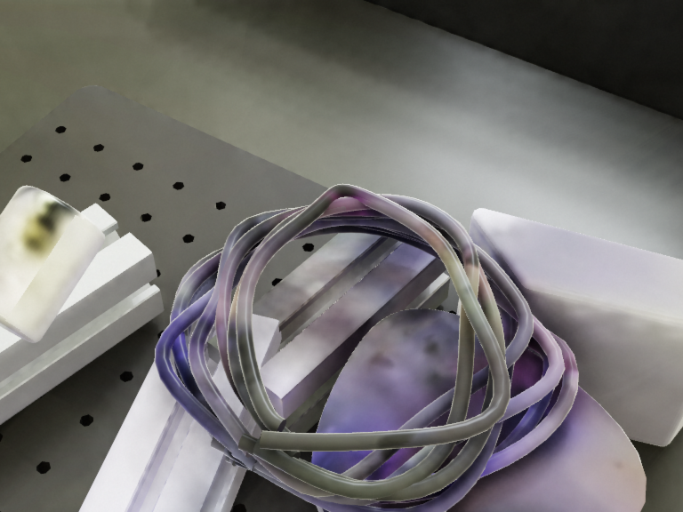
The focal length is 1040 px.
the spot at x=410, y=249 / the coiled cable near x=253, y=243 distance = 7.4 centimeters
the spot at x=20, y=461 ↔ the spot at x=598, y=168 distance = 31.9 centimeters
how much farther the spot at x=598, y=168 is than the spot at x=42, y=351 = 13.3 centimeters
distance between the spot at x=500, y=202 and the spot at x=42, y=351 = 23.9 centimeters
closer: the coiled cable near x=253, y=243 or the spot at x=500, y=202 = the coiled cable near x=253, y=243
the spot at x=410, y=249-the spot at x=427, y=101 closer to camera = the spot at x=410, y=249
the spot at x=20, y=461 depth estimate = 41.4 centimeters
